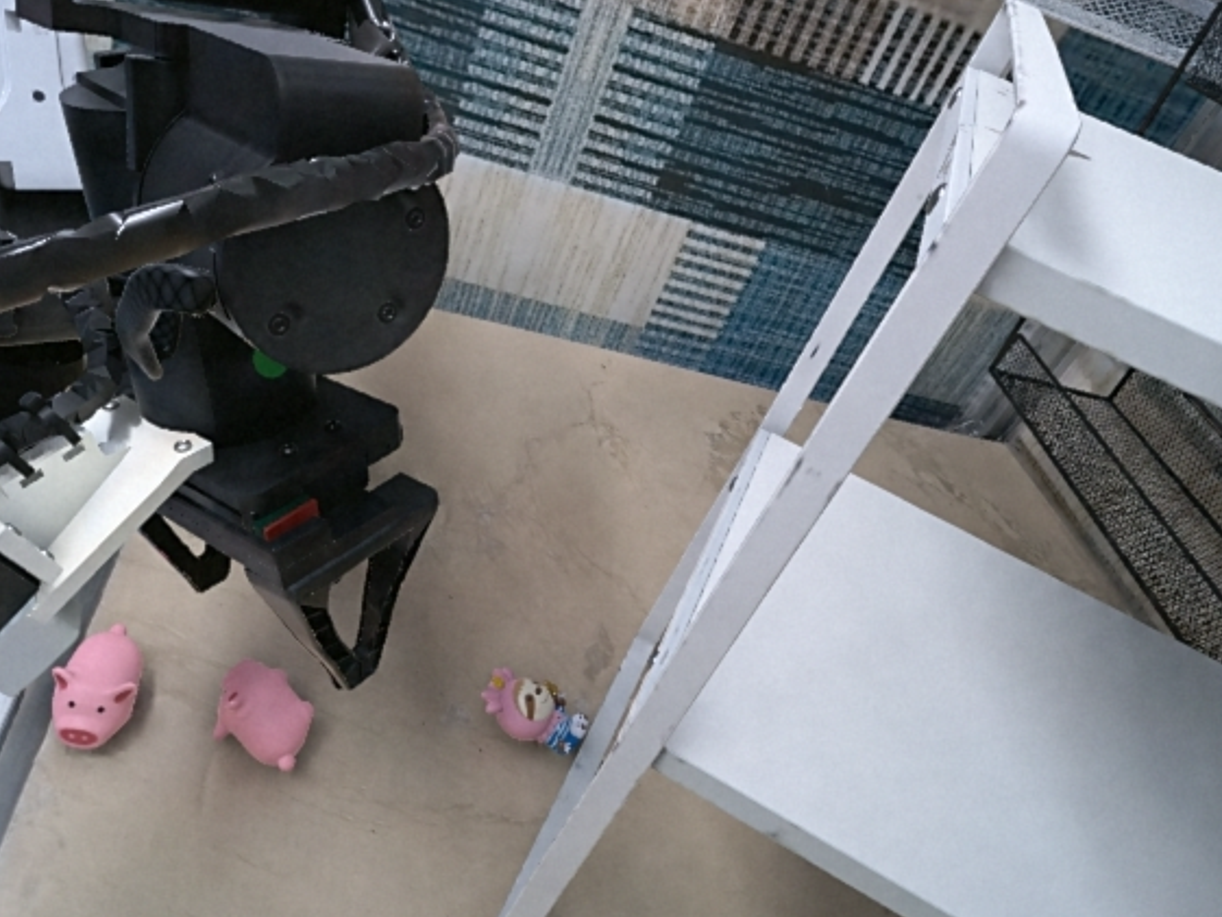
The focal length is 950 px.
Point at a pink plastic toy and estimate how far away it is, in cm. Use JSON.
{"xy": [284, 722], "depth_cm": 40.2}
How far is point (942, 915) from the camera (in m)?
0.27
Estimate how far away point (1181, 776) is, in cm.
34.1
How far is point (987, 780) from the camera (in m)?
0.31
